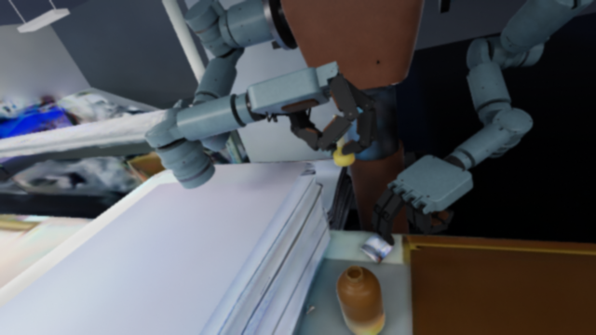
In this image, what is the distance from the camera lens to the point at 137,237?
1.588 ft

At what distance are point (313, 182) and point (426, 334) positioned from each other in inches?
12.07

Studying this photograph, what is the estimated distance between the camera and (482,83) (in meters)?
0.59

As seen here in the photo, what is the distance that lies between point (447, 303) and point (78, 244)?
698mm

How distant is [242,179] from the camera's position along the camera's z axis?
0.57 metres

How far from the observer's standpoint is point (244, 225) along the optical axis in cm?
43.2

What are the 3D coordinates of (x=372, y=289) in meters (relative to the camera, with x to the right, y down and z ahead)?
(0.108, 0.179, 0.379)

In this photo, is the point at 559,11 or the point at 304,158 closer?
the point at 559,11

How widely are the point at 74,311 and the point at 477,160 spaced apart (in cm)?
70.1

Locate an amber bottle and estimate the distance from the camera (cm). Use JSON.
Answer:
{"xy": [363, 317], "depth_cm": 38.7}

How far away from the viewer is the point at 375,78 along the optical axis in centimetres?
54.7

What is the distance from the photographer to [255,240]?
15.54 inches

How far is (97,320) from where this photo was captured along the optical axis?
0.34m

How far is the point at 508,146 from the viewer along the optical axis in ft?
1.78

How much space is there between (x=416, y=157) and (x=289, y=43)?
405mm

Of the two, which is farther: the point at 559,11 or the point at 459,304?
the point at 559,11

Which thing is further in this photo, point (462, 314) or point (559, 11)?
point (559, 11)

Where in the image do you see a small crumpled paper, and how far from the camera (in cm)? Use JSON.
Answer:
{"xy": [377, 250], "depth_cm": 54.0}

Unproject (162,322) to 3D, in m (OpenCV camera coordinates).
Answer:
(-0.164, 0.188, 0.315)
